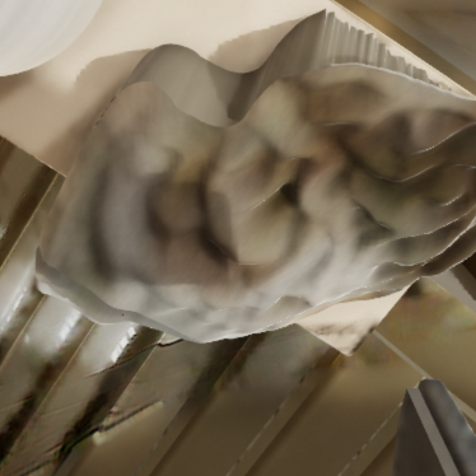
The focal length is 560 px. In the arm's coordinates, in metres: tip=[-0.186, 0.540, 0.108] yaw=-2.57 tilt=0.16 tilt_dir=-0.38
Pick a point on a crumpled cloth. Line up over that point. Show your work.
Crumpled cloth: pixel (307, 204)
Spot straight below the gripper: (222, 286)
Offset right in the image ≈ 0.024 m
Offset up in the image ≈ 0.024 m
Image right, in the arm's axes = (cos(yaw), sin(yaw)) = (cos(-2.57), sin(-2.57)) = (-0.841, -0.541)
Image up, in the arm's axes = (-sin(yaw), cos(yaw)) = (0.541, -0.841)
Move = offset right · image right + offset up · image up = 0.024 · (-0.841, -0.541) + 0.024 · (0.541, -0.841) = (-0.007, -0.033) m
Goal = tip + move = (-0.186, 0.540) + (-0.007, -0.033) = (-0.193, 0.507) m
Length of the move = √((-0.007)² + (-0.033)²) = 0.034 m
Lined up before moving (within 0.02 m)? 0.034 ≥ 0.02, so no
